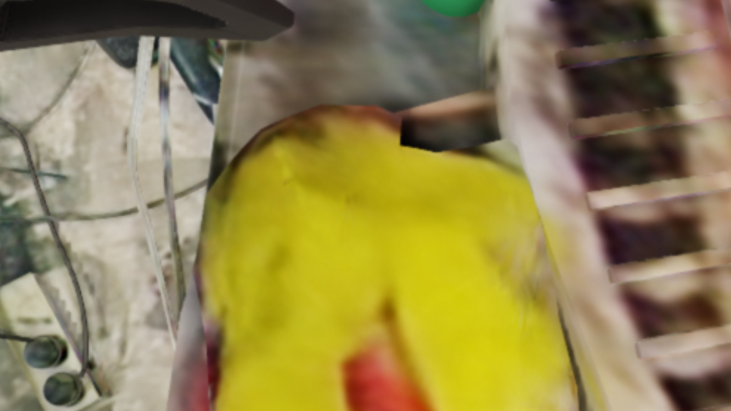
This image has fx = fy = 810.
Query: Report the point-to-point distance between the hose at pixel [142, 87] and pixel [39, 36]. Report lengths in millimeters.
Result: 550 mm
Query: Report the point-to-point distance between pixel [714, 259] and the cream power strip at pixel [27, 300]. Report lengths in millimeters.
Result: 808 mm
Query: Report the point-to-point distance between pixel [36, 17] and pixel [378, 116]. Report lengths in millimeters.
Result: 88 mm
Query: Report the point-to-point distance between pixel [533, 130] and pixel [600, 311]. Report lengths in millimeters.
Result: 52 mm
Query: Quick one: depth of the cream power strip at pixel [27, 300], in millimeters?
Result: 879 mm
